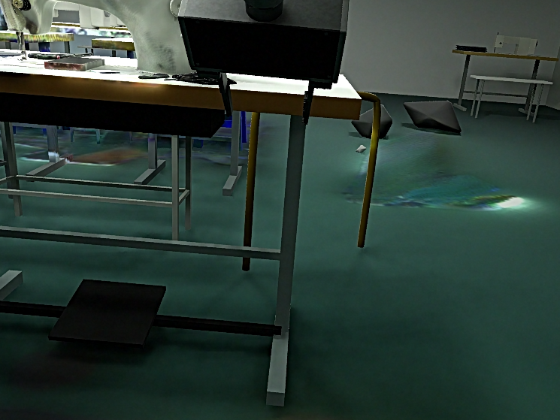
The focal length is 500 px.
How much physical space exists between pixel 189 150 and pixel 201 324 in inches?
34.94

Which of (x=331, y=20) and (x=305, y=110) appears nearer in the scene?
(x=331, y=20)

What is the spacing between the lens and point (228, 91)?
0.594 m

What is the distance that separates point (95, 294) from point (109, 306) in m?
0.073

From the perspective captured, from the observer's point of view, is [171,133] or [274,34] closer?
[274,34]

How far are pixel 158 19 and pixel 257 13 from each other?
663 millimetres

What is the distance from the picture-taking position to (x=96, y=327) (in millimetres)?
1388

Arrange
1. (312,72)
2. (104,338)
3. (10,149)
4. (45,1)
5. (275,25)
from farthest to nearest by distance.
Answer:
(10,149) > (104,338) > (45,1) > (312,72) > (275,25)

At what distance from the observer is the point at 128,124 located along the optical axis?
3.519 ft

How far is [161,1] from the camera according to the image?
1.029m

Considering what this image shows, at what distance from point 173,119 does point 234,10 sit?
61.9cm

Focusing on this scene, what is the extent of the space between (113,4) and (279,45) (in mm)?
712

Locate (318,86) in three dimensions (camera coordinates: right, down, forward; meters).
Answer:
(0.042, -0.136, 0.545)

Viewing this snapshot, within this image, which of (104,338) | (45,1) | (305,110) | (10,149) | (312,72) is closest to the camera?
(312,72)

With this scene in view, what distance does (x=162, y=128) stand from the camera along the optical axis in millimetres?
1072

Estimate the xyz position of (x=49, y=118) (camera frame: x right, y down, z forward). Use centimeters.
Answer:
(-49.9, -19.9, 107.7)

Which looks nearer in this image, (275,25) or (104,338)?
(275,25)

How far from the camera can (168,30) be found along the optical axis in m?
1.045

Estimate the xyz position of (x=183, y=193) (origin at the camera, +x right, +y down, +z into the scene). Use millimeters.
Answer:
(-407, -70, 2103)

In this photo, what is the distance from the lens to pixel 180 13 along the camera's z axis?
18.52 inches

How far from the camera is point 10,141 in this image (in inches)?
83.16

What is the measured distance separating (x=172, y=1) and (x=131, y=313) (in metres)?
0.869

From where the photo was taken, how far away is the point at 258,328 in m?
1.434
